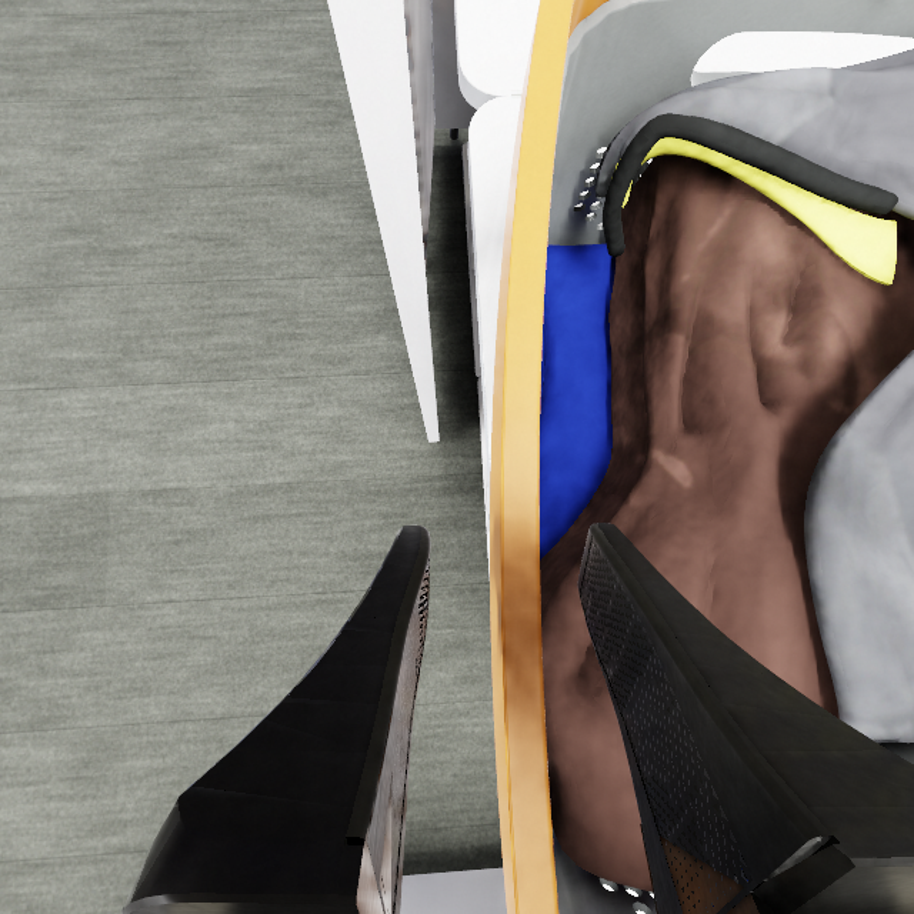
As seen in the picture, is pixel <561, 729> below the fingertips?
Yes
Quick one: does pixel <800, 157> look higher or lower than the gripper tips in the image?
Higher
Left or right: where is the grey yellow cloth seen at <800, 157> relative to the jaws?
Right
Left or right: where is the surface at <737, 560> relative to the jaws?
Right
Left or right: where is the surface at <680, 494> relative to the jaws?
Right
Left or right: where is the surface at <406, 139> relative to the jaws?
Left
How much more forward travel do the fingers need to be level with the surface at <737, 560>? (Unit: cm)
5.9 centimetres
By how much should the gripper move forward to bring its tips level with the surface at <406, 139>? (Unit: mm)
160 millimetres
